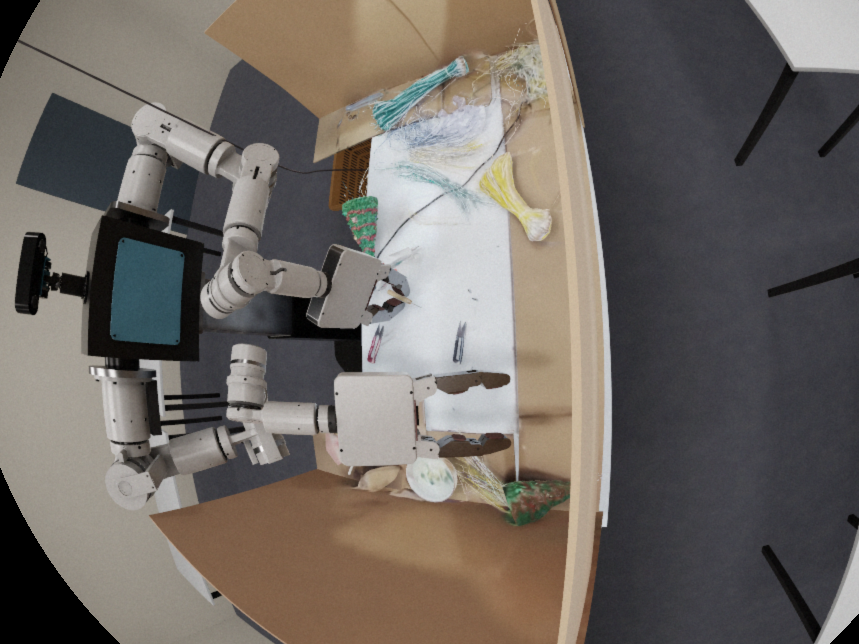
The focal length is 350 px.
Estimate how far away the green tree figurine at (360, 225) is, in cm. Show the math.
True size ~ 12.9 cm
Edge pixels: (360, 196), (360, 246)
Size in the image = 246 - 196 = 50 px
Distance = focal length * true size / size in the image = 350 * 12.9 / 50 = 90.3 cm
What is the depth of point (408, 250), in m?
0.828
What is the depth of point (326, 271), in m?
0.607
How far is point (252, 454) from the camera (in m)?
0.660
